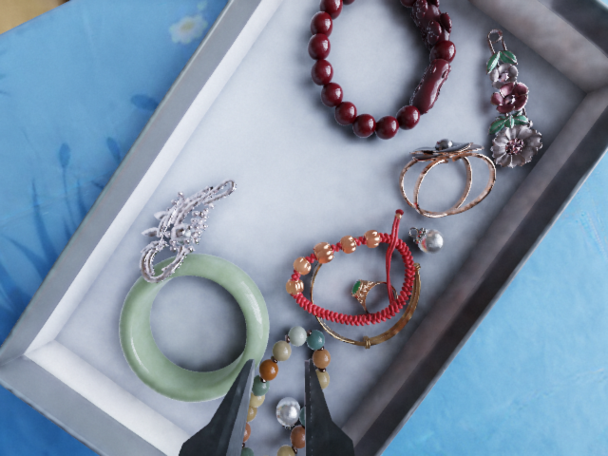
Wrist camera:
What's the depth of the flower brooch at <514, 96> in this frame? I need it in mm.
139 mm
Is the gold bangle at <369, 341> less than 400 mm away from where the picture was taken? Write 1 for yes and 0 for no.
1
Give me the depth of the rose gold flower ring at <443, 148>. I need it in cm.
12.9 cm
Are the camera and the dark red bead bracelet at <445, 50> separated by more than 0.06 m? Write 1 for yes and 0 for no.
1
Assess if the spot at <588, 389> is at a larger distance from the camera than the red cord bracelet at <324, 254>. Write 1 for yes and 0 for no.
1
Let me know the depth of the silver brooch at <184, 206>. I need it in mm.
146 mm
